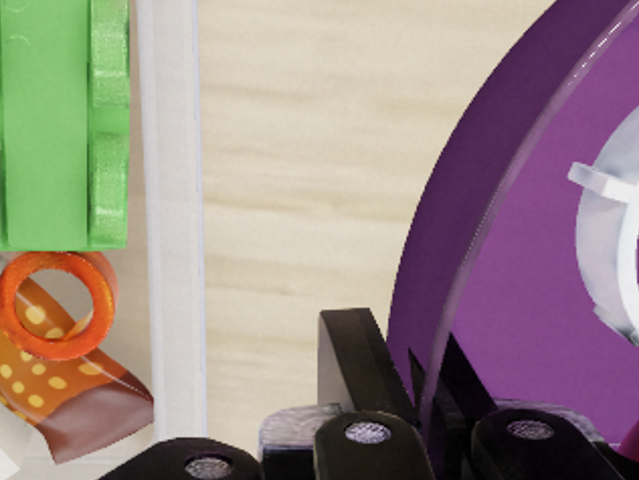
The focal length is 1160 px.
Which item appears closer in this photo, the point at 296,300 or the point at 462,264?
the point at 462,264

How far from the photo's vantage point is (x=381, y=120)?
40.9cm

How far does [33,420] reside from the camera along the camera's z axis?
1.380 feet

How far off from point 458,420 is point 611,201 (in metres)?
0.086

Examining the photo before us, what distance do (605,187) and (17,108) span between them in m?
0.223

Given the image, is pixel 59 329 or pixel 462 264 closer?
pixel 462 264

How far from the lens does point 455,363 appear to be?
6.02 inches

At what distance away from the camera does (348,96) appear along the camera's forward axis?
1.330ft

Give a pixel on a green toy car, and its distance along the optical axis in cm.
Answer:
(19, 65), 36.5 cm

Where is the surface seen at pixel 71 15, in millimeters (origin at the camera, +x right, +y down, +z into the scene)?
(-78, -71, 361)

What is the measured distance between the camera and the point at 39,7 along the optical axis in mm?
359

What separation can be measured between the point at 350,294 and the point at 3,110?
0.144m

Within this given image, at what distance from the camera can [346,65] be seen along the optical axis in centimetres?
40.1

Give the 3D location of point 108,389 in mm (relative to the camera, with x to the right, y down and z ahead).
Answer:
(-78, 55, 422)

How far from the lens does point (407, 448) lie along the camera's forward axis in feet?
0.405

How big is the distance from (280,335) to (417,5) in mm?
129

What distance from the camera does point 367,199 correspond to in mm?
419
